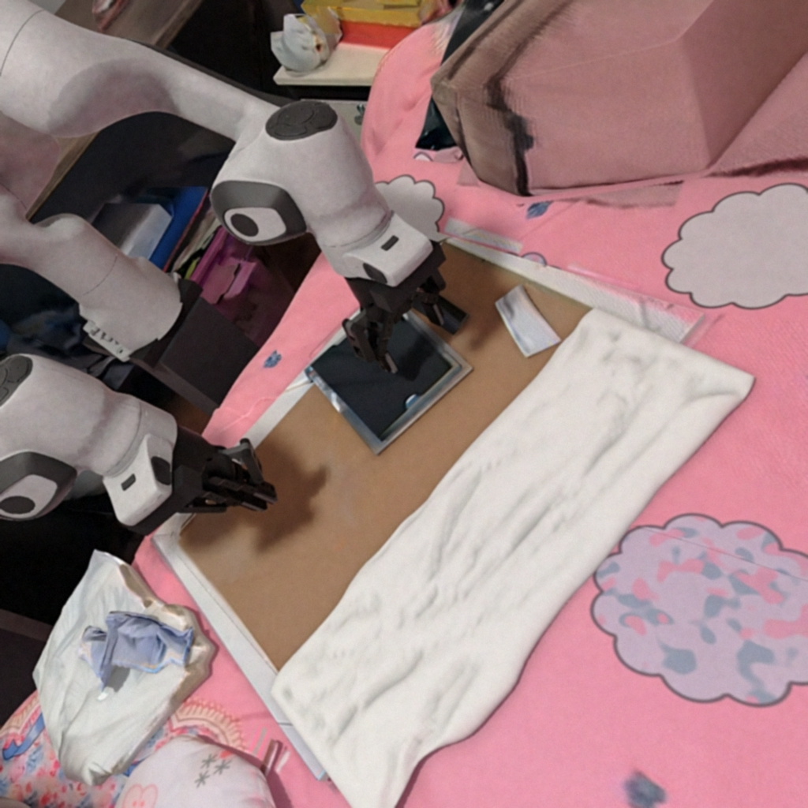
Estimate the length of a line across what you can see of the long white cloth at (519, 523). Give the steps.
Physical size ≈ 59.5 cm
Edges: (324, 769), (668, 338)
Size in the image = √((668 − 324)² + (769 − 338)²) = 551 px
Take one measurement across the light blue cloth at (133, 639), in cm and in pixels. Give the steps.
Physical size ≈ 7.7 cm
Edges: (125, 611), (143, 671)
Size in the image = √((143 − 125)² + (671 − 611)²) = 63 px
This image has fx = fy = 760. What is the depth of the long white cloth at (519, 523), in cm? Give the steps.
Distance from the camera = focal length × physical size / size in the image = 760 × 59.5 / 551 = 82.1 cm
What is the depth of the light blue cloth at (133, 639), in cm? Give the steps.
Distance from the camera = focal length × physical size / size in the image = 760 × 7.7 / 63 = 92.9 cm
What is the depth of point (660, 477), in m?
0.781
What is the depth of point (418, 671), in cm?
78.3
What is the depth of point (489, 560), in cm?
81.7
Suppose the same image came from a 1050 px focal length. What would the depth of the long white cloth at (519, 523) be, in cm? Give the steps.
Distance from the camera = focal length × physical size / size in the image = 1050 × 59.5 / 551 = 113.4 cm
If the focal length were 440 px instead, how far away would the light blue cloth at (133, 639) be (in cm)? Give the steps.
Distance from the camera = focal length × physical size / size in the image = 440 × 7.7 / 63 = 53.8 cm
